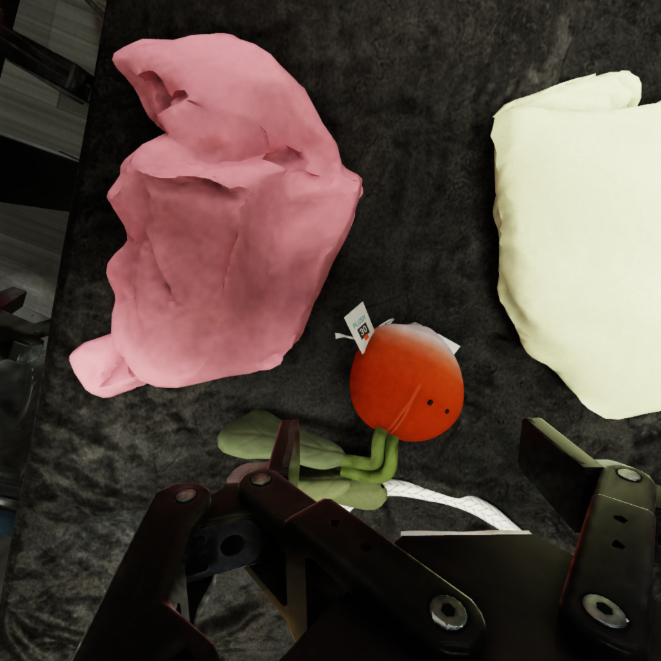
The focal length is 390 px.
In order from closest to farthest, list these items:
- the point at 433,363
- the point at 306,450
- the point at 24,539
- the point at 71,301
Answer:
the point at 433,363 < the point at 306,450 < the point at 71,301 < the point at 24,539

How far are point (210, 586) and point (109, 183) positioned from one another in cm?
26.2

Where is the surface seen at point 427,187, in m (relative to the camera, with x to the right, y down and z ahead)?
(0.067, -0.099, 0.271)

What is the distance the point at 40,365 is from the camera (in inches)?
46.72

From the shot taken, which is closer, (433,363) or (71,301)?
(433,363)

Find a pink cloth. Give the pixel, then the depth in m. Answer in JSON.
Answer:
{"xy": [273, 237], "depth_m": 0.224}

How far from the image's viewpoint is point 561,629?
64 millimetres

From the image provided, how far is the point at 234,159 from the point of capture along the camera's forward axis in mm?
199

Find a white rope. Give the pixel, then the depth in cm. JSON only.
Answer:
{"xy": [473, 505], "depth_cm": 30.7}

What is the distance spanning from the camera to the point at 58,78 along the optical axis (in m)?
0.273

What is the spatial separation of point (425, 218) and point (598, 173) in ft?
0.332

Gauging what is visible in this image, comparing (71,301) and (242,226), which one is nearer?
(242,226)

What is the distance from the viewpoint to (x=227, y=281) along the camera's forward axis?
0.206 metres

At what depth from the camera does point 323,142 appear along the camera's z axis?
231mm

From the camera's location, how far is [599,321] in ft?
0.772

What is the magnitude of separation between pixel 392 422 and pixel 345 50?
23.8 cm

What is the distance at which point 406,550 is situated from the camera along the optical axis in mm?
84

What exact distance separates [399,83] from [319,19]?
6.3cm

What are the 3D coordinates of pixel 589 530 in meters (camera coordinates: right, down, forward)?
(0.053, 0.041, 0.080)
